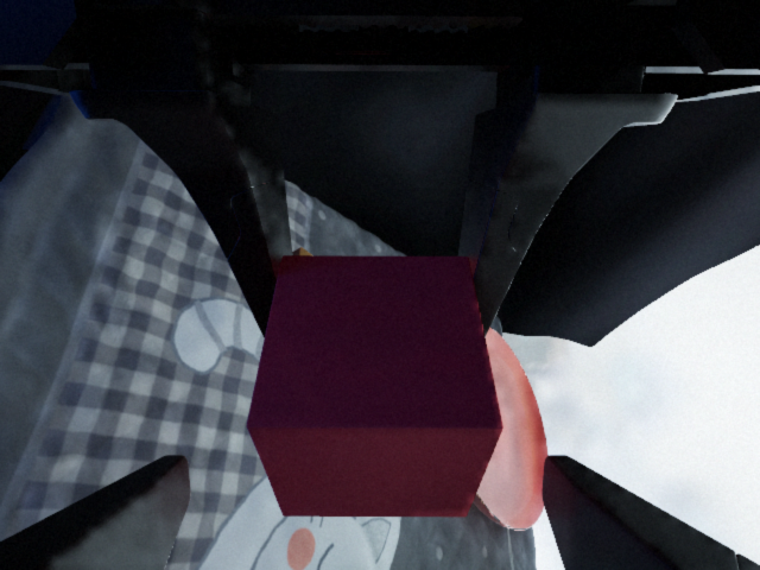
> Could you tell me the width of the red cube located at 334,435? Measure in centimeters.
5.0 cm
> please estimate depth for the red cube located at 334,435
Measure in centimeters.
9.1 cm
